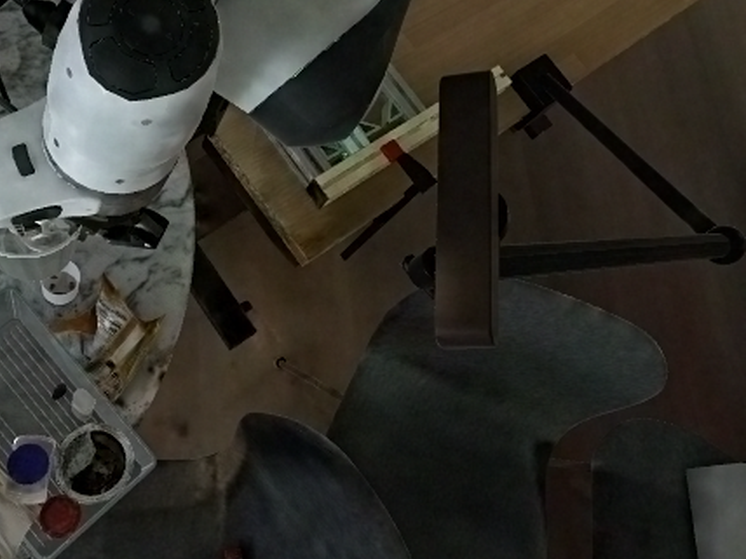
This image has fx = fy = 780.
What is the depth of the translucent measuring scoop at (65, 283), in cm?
99.4
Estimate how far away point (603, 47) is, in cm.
143.8
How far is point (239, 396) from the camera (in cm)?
174.1
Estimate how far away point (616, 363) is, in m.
1.169
